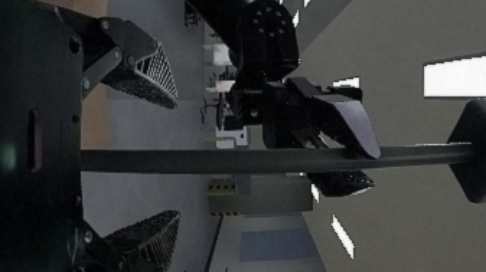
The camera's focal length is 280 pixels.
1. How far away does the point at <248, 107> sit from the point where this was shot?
The point at <248, 107> is at a depth of 34.1 cm.
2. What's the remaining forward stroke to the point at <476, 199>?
Depth-wise, along the approach, the point at <476, 199> lies in front of the fingers by 3.8 cm.
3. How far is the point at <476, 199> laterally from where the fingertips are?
The sideways correction needed to align the end effector with the point at <476, 199> is 25.6 cm right.
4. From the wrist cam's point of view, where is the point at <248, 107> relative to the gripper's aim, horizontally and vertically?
Aligning the claw with the point at <248, 107> in the gripper's own frame takes 2.5 cm right and 6.3 cm up.
